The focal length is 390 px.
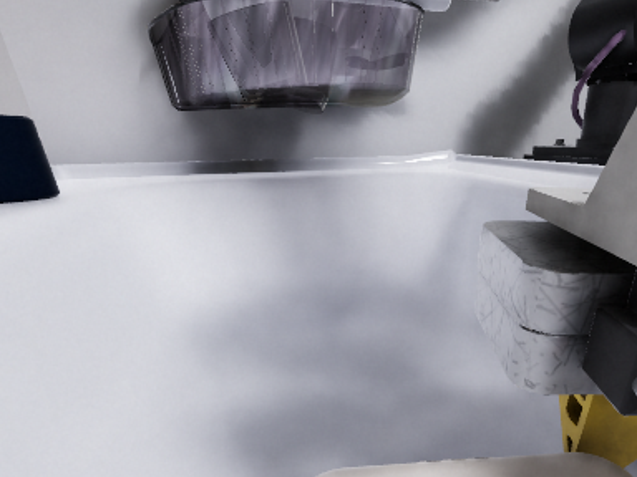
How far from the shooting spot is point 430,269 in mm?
394

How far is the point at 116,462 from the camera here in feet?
0.653

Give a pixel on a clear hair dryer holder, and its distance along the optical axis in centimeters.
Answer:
(243,63), 39.4 centimeters

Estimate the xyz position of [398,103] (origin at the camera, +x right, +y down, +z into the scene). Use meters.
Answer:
(0.122, -0.163, 0.535)

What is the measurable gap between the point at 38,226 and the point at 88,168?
0.272 m

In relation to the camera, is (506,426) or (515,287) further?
(506,426)

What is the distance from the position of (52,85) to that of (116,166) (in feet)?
0.287

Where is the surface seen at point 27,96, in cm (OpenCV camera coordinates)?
(-26.9, -12.5, 52.4)

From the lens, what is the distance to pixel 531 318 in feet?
0.179

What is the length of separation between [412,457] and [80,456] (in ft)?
0.514

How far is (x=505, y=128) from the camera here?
546 millimetres

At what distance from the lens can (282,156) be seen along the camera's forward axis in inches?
21.38

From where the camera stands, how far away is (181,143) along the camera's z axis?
0.537 metres

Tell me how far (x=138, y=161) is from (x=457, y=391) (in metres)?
0.451

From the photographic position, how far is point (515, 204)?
0.298 meters

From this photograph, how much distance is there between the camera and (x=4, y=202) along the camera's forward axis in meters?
0.313

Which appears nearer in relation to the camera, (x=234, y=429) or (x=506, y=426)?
(x=506, y=426)

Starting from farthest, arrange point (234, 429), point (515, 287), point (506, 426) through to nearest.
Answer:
1. point (234, 429)
2. point (506, 426)
3. point (515, 287)
